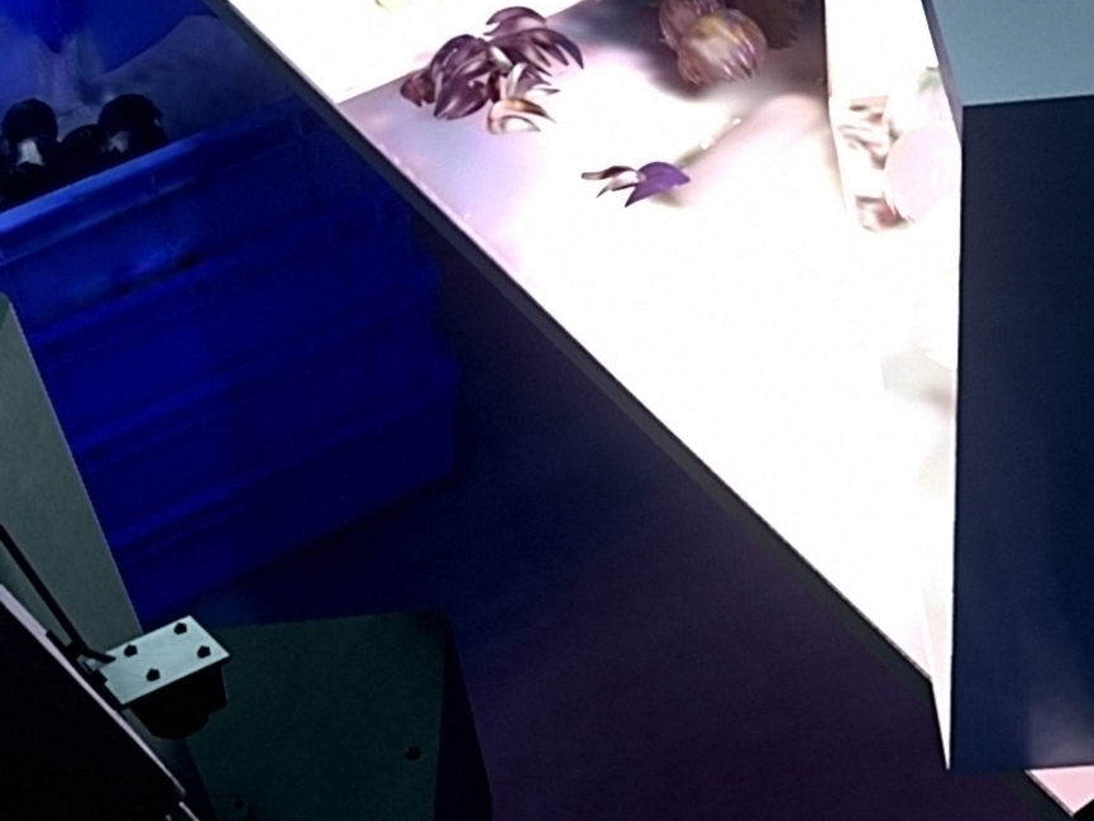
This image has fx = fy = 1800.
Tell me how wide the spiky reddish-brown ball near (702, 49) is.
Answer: Approx. 0.07 m.
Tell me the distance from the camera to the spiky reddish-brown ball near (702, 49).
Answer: Approx. 1.31 m.
